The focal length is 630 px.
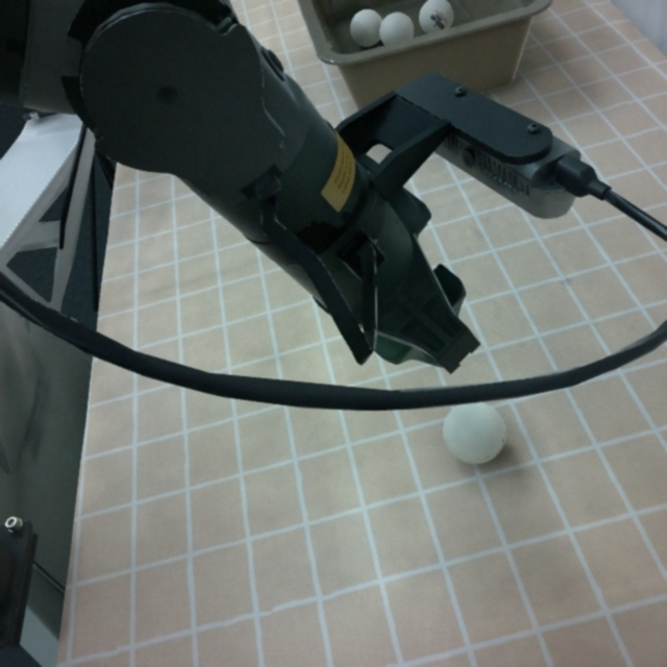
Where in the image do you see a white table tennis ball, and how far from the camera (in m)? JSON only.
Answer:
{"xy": [475, 442], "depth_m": 0.392}

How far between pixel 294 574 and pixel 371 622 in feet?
0.186

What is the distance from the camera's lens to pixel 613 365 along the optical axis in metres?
0.149

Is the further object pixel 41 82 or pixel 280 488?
pixel 280 488

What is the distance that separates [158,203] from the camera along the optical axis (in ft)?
2.171

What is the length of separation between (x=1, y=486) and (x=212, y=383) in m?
0.679

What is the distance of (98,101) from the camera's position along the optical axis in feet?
0.597

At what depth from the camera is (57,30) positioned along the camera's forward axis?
0.169 meters

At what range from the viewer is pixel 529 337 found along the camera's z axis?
1.551 ft

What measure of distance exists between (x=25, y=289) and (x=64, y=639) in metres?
0.516

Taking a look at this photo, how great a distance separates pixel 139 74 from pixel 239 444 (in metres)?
0.324

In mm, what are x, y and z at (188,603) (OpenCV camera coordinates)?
(-92, 171, 399)

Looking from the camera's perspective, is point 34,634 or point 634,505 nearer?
point 634,505

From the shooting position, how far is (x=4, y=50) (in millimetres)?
166

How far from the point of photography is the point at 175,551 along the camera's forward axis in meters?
0.422

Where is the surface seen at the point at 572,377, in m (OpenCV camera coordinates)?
(0.055, 0.010, 0.144)

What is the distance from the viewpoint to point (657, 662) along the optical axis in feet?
1.093

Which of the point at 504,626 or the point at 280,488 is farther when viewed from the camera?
the point at 280,488
